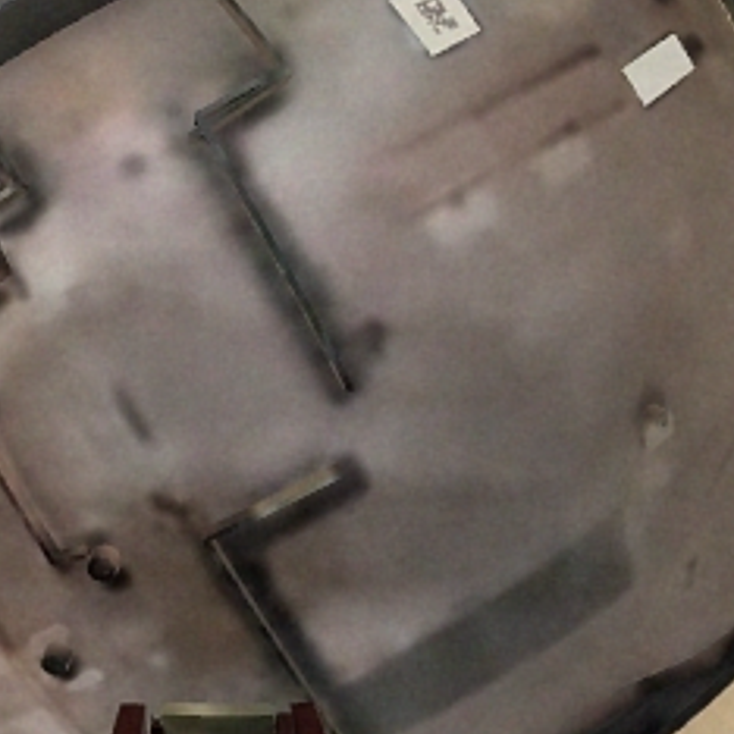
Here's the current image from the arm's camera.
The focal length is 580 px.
Query: Could you estimate how far the laptop bottom case located at (x=280, y=196) is from the camera (centimetres)?
Result: 9.2 centimetres
Query: Could you estimate how far point (x=509, y=453) is from the camera (centimetres)?
Result: 11.0 centimetres
Query: Could you estimate how far point (x=130, y=365) is from the camera (centimetres)?
Result: 8.9 centimetres
